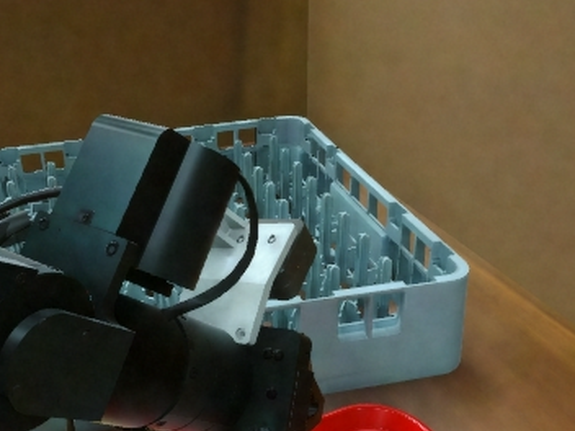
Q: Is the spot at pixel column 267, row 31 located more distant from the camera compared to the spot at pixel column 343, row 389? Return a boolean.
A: true
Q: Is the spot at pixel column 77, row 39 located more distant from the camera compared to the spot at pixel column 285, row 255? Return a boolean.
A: true
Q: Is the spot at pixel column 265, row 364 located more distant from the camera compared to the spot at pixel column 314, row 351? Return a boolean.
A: false
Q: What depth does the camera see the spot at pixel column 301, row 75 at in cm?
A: 126.7 centimetres
